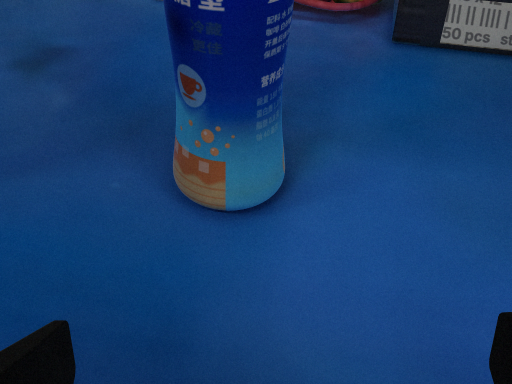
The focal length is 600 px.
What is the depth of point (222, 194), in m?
0.307
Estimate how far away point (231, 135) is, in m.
0.288
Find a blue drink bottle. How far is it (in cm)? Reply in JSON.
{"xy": [237, 94], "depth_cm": 27.5}
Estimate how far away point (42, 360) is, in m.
0.110
